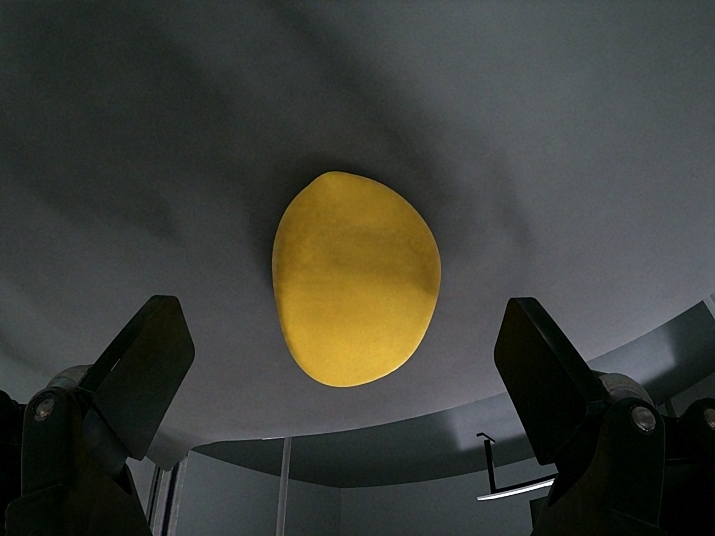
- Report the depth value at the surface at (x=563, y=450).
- 4.5 centimeters
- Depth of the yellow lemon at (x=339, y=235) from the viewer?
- 7.3 centimeters
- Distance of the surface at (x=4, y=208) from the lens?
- 9.4 centimeters
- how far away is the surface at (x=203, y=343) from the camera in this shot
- 17.4 centimeters
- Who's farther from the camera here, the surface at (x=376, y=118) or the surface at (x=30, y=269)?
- The surface at (x=30, y=269)
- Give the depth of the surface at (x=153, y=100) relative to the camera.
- 7.4 centimeters
